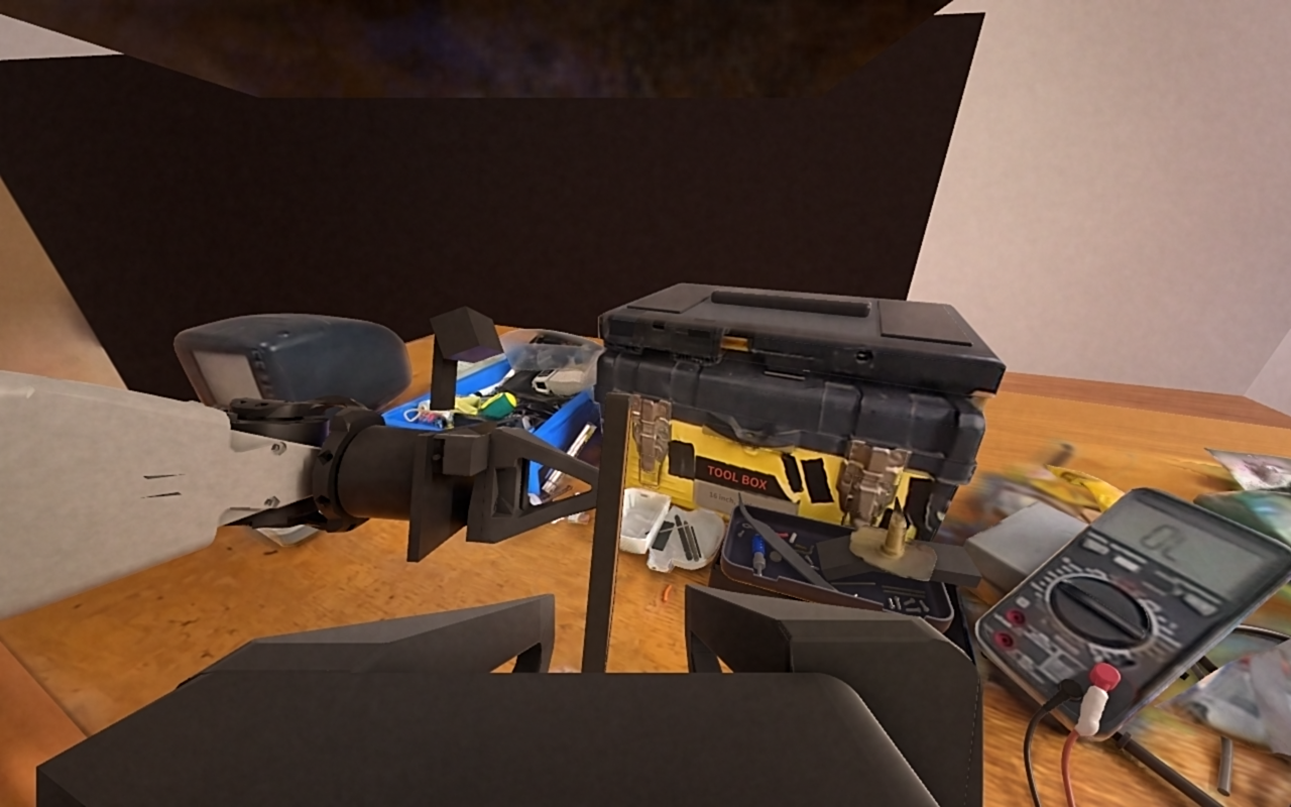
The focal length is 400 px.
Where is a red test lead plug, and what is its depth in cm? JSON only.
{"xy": [1105, 679], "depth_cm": 24.4}
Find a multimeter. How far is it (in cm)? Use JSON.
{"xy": [1171, 567], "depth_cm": 27.2}
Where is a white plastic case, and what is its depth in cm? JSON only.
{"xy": [644, 511], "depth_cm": 46.6}
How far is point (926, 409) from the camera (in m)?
0.326
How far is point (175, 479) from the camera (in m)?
0.184
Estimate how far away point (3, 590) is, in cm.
14.4
